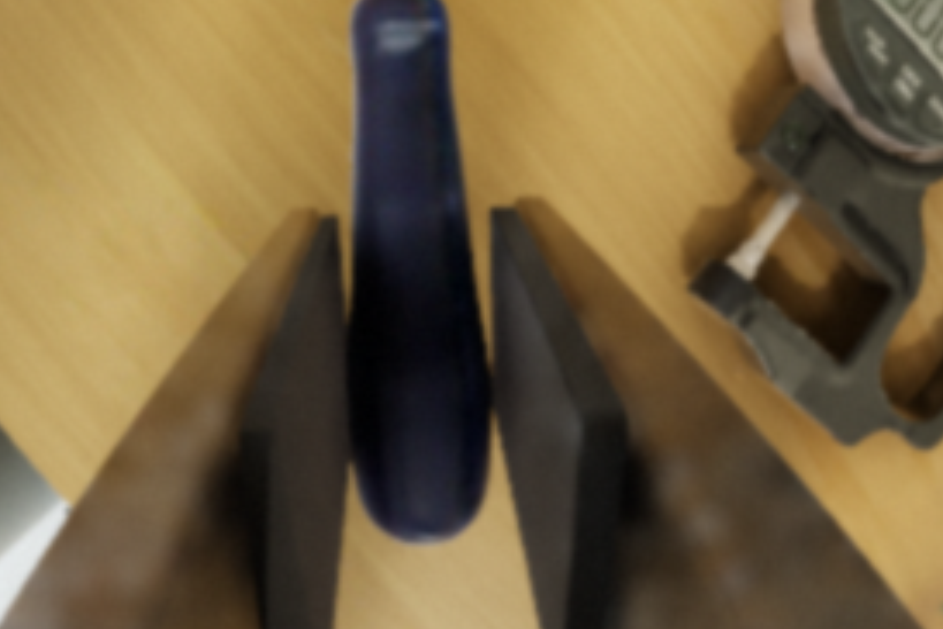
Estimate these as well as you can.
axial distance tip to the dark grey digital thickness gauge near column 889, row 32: 1.4 inches.
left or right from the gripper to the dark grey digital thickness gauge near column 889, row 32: Right.
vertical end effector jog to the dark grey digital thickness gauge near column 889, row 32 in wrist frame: 1.7 inches up.
